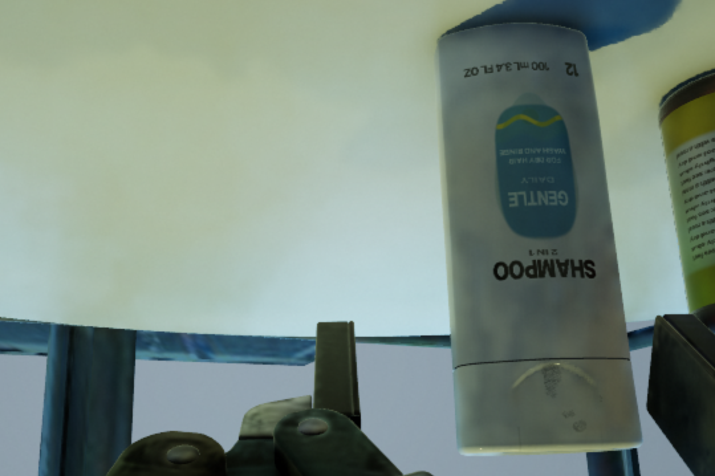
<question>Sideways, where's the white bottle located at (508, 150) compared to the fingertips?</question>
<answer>Right by 0.6 in</answer>
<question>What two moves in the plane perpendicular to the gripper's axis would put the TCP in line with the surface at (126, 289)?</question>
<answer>Left by 6.2 in, down by 4.5 in</answer>
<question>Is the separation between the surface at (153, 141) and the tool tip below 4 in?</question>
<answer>No</answer>
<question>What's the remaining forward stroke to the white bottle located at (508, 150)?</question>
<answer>2.8 in</answer>
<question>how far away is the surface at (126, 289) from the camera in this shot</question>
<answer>20.6 in</answer>
